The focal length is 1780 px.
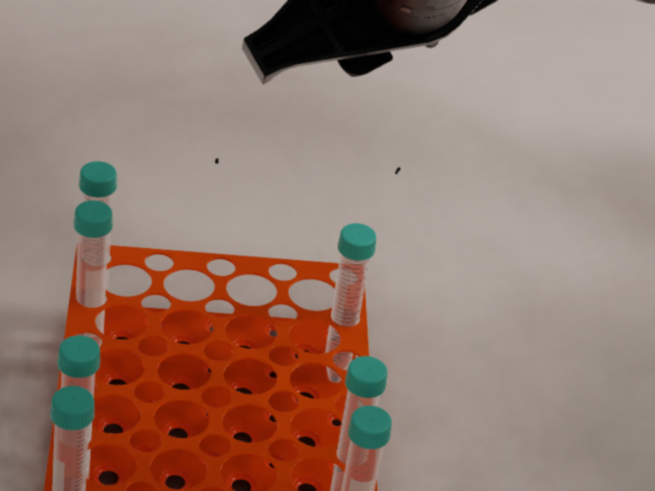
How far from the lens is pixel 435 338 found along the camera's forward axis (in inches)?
43.70

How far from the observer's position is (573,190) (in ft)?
4.098

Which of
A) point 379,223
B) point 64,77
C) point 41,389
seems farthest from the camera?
point 64,77

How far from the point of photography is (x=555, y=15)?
1.430 m

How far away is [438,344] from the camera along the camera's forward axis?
43.54 inches

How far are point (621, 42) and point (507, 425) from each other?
1.515 feet

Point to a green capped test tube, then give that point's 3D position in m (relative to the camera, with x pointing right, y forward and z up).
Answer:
[94,249], at (-0.128, 0.982, -0.002)

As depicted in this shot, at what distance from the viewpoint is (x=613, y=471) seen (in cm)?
103.9

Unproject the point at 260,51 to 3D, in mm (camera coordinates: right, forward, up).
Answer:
(-30, 806, 88)

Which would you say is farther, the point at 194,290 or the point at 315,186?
the point at 315,186

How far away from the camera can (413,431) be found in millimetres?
1044

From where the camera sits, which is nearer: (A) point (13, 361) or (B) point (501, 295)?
(A) point (13, 361)

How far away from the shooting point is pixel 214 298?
102.8 centimetres

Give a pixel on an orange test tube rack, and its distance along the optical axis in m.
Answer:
(141, 443), 0.997 m

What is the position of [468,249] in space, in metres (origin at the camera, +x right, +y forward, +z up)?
(0.094, 1.183, -0.003)

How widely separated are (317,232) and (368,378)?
0.290m

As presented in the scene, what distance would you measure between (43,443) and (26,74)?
364 millimetres

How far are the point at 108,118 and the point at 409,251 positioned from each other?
0.238 metres

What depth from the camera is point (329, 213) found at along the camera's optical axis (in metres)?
1.195
